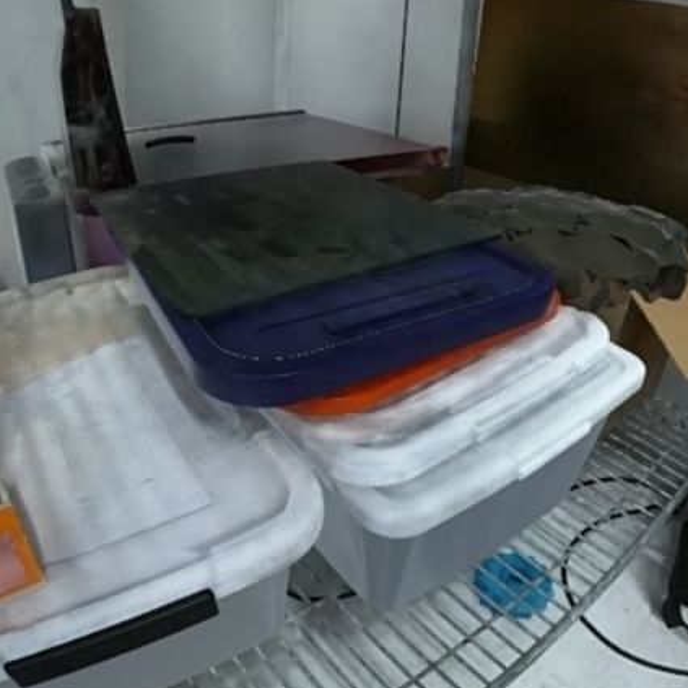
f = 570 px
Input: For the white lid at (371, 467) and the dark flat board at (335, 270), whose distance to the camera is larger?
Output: dark flat board
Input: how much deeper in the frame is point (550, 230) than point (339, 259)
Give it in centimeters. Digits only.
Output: 7.9
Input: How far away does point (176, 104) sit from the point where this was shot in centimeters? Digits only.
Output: 106.8
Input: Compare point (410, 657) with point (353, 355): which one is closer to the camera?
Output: point (353, 355)
